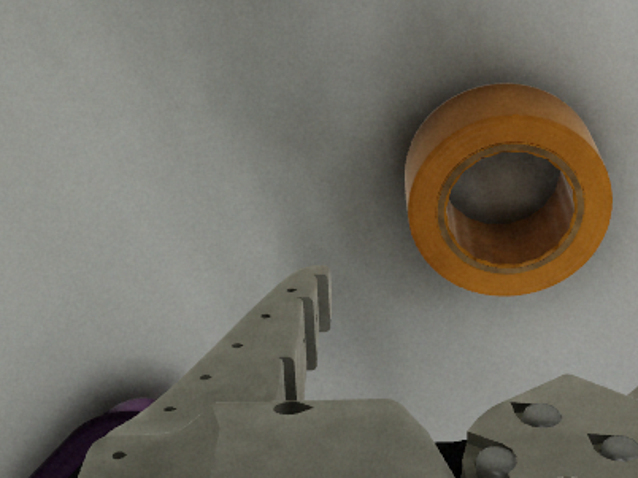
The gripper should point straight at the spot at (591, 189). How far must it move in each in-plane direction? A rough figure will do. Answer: right: 0.04 metres, up: 0.01 metres
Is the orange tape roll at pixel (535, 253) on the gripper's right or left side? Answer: right
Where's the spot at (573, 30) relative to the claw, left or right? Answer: right
